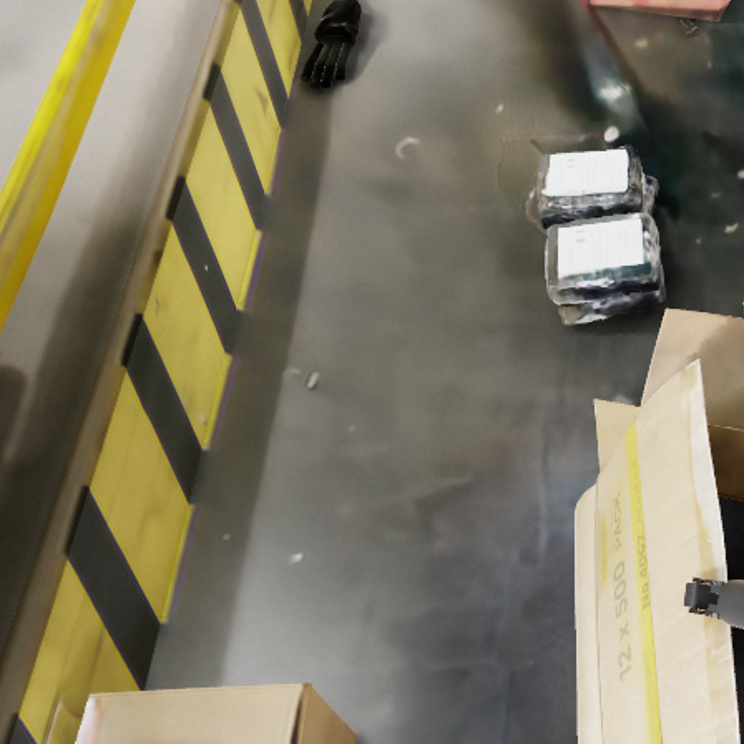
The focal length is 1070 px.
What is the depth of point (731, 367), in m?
1.350
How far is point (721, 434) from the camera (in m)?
1.358
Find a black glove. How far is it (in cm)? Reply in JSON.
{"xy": [334, 35], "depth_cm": 244.8}
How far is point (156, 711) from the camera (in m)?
1.327
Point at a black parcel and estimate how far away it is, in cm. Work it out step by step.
Location: (621, 259)
Endpoints: (544, 265), (659, 251)
Size in the image = √((659 − 544)² + (265 − 251)²) = 116 px
True size ≈ 19.0 cm
Depth = focal length × true size ÷ size in the image = 1070 × 19.0 ÷ 116 = 175.3 cm
